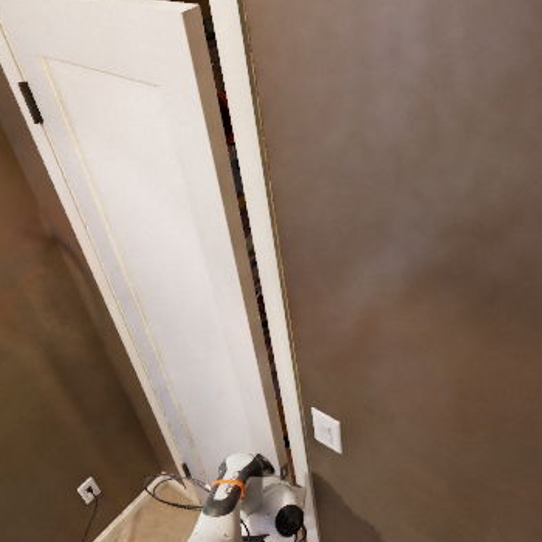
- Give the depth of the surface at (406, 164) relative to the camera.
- approximately 0.720 meters
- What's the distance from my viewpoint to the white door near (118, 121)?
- approximately 1.062 meters
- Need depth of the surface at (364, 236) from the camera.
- approximately 0.835 meters
